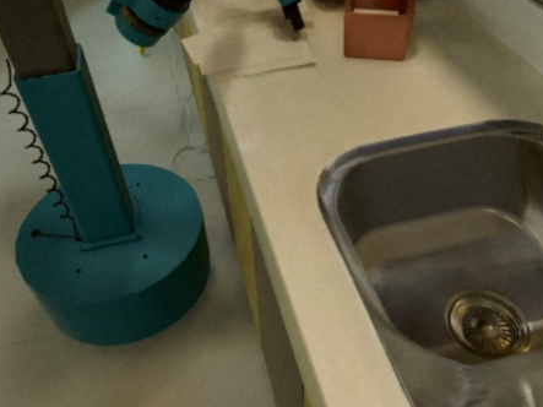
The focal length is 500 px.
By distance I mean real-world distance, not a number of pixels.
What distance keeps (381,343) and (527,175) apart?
0.482 metres

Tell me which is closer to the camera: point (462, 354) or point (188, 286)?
point (462, 354)

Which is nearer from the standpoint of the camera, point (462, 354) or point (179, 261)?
point (462, 354)

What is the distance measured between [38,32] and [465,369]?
0.983 meters

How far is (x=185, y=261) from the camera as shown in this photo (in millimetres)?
1434

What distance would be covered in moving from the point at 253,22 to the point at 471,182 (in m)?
0.580

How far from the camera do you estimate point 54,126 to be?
1.163 meters

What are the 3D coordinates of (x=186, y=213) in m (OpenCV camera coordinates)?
(-0.261, 0.032, 1.544)

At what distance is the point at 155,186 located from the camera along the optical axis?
5.355 ft

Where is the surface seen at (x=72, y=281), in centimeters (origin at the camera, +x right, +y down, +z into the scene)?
(-54.6, 21.3, 138.2)

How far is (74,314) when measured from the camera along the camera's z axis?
1381 millimetres

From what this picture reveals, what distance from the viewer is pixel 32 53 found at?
1.038 metres

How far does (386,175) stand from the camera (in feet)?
2.766

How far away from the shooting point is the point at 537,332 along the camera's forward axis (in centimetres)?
76.3

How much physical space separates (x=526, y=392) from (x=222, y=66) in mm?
738

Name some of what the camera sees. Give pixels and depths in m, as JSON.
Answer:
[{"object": "white paper towel", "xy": [215, 27], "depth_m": 1.092}]

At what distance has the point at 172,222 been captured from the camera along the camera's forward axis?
1.521m
